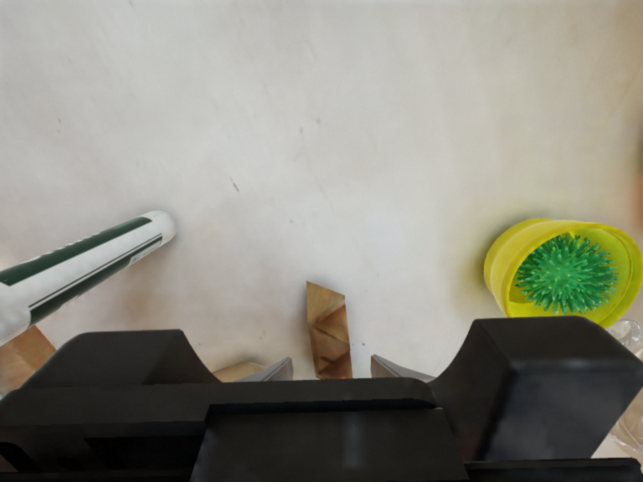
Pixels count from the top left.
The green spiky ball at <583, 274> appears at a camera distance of 12.6 centimetres.
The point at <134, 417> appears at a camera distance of 3.5 centimetres.
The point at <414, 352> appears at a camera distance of 18.2 centimetres.
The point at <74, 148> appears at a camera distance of 14.5 centimetres.
